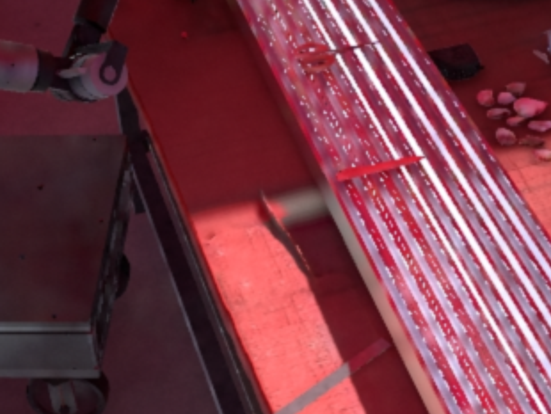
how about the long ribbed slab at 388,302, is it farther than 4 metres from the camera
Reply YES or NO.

NO

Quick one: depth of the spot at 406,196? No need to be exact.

Roughly 1.7 metres.

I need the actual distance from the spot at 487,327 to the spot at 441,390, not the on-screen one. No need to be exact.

Roughly 0.1 metres in a straight line.

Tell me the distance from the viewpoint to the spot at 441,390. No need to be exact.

That's 1.5 metres.

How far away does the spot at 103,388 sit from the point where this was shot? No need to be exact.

Its depth is about 2.3 metres.

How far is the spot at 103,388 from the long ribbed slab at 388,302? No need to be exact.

The distance is about 0.9 metres.

